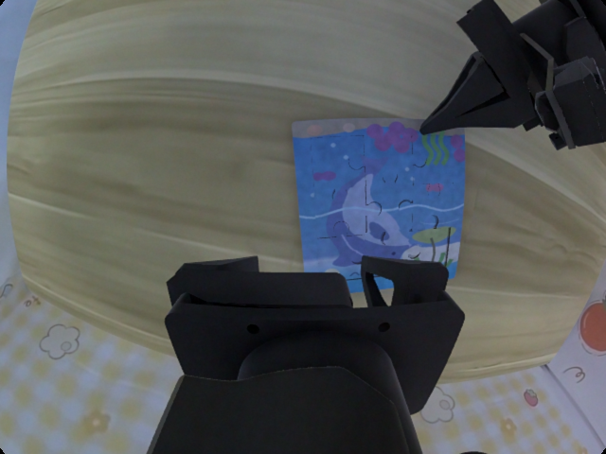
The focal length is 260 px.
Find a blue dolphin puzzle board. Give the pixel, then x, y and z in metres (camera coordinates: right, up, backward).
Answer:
[307, 232], at (0.003, -0.004, -0.205)

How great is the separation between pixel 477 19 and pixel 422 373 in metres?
0.171

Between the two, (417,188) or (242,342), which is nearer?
(242,342)

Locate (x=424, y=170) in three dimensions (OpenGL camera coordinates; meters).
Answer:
(0.099, 0.046, -0.191)

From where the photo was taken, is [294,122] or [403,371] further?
[294,122]

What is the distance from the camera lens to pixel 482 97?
0.373 feet

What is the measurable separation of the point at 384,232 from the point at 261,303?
0.151 meters

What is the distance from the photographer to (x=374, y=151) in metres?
0.187

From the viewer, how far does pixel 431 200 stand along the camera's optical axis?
19.8 cm

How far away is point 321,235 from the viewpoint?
206mm

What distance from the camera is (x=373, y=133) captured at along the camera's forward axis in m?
0.183

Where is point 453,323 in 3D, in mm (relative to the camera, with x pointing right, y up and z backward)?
(51, -33, -74)

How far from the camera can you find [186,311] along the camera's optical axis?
73mm

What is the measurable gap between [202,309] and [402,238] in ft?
0.581

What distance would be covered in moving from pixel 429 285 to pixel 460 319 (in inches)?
1.15

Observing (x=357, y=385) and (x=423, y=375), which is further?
(x=423, y=375)

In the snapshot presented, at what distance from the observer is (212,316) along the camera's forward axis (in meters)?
0.072

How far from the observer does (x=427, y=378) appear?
8.3 centimetres
